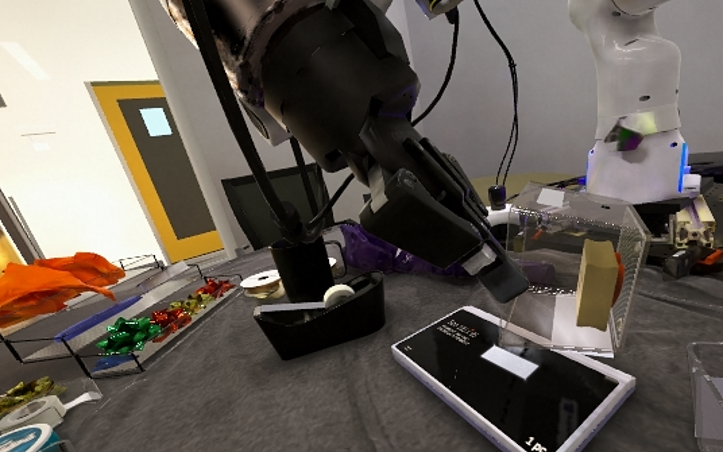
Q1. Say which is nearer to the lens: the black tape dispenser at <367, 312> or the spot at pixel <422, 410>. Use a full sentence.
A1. The black tape dispenser at <367, 312> and the spot at pixel <422, 410> differ in depth, and the closer of them is the spot at pixel <422, 410>.

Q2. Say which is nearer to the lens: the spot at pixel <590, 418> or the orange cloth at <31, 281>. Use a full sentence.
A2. The spot at pixel <590, 418> and the orange cloth at <31, 281> differ in depth, and the closer of them is the spot at pixel <590, 418>.

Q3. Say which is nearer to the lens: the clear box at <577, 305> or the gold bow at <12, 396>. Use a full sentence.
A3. The clear box at <577, 305> and the gold bow at <12, 396> differ in depth, and the closer of them is the clear box.

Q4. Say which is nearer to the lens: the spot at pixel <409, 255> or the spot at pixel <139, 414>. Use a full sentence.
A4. The spot at pixel <409, 255> and the spot at pixel <139, 414> differ in depth, and the closer of them is the spot at pixel <139, 414>.

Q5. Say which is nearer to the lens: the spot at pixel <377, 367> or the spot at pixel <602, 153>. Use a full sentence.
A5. The spot at pixel <377, 367> and the spot at pixel <602, 153> differ in depth, and the closer of them is the spot at pixel <377, 367>.

